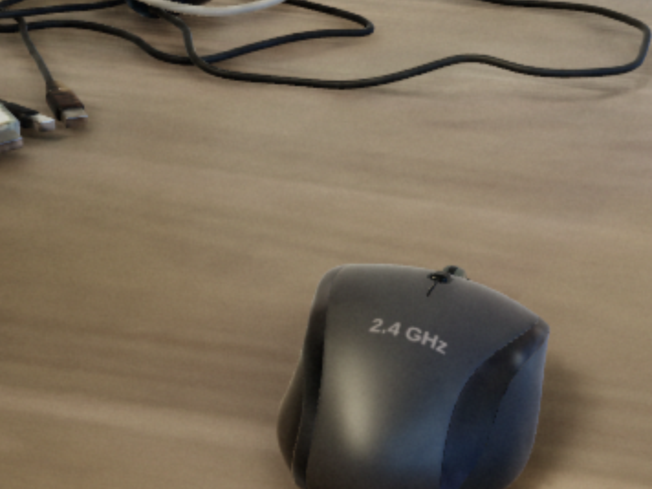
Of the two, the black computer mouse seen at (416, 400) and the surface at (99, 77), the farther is the surface at (99, 77).
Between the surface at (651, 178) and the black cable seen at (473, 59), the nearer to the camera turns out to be the surface at (651, 178).
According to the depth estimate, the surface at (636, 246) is 489 mm from the camera.
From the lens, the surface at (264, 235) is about 490 mm away.
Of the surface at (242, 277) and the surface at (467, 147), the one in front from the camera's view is the surface at (242, 277).
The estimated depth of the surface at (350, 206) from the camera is 515 mm.
